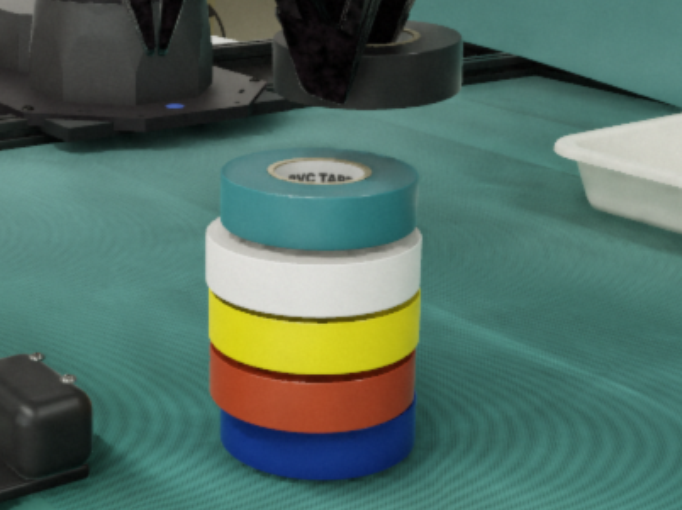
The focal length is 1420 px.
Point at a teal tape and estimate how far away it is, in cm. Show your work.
Position in the image: (314, 200)
Edge pixels: (220, 199), (416, 199)
Size in the image = 416 - 220 = 196 px
True size ≈ 6.8 cm
Distance from the camera = focal length · true size / size in the image = 1420 · 6.8 / 196 = 49.3 cm
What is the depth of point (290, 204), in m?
0.475
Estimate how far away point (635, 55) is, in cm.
114.6
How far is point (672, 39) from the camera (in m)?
1.124
